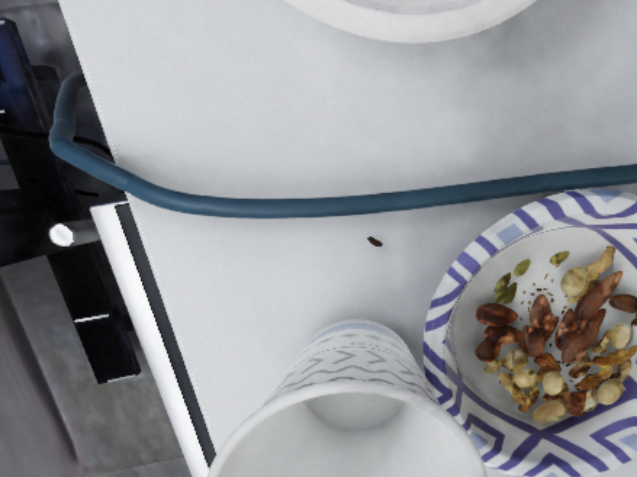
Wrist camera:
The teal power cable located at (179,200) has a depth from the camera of 235 millimetres.
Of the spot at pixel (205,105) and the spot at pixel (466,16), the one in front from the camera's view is the spot at pixel (466,16).
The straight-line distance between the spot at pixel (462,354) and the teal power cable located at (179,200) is 150 millimetres.
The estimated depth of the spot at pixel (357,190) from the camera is 251 millimetres.
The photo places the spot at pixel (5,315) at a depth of 1196 millimetres.
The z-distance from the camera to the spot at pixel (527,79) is 237 millimetres.
